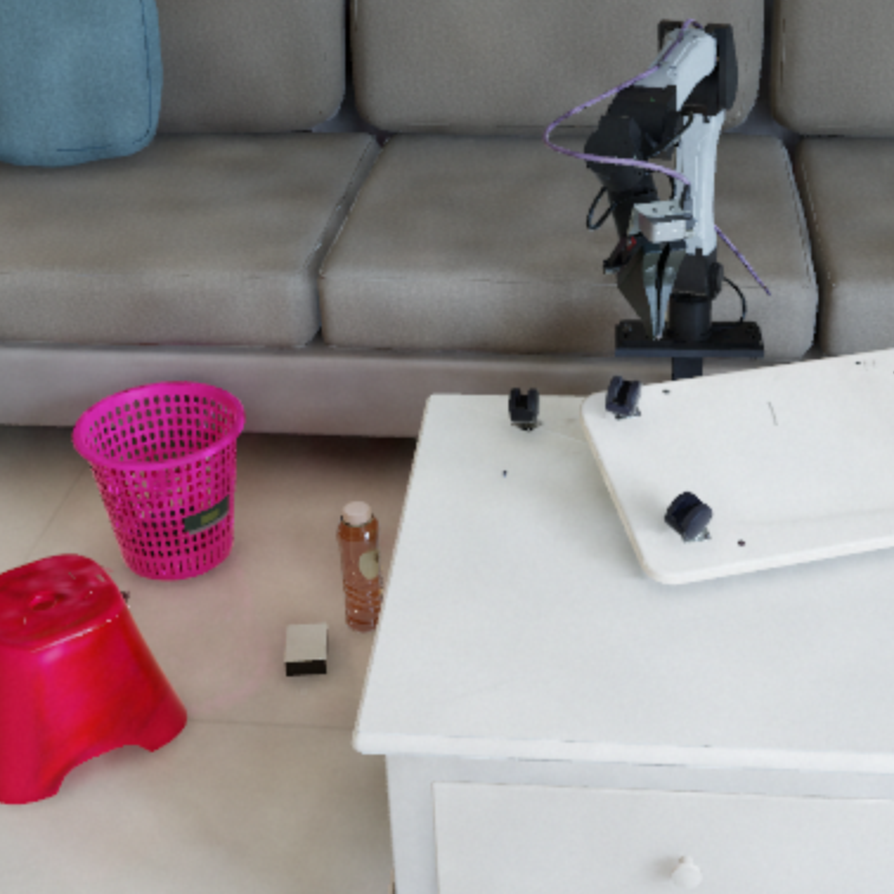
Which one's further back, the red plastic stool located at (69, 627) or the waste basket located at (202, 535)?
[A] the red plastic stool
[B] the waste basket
B
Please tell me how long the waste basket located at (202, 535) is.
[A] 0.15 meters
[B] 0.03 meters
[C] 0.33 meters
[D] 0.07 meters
C
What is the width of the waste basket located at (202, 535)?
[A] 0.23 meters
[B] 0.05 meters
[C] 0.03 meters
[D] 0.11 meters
A
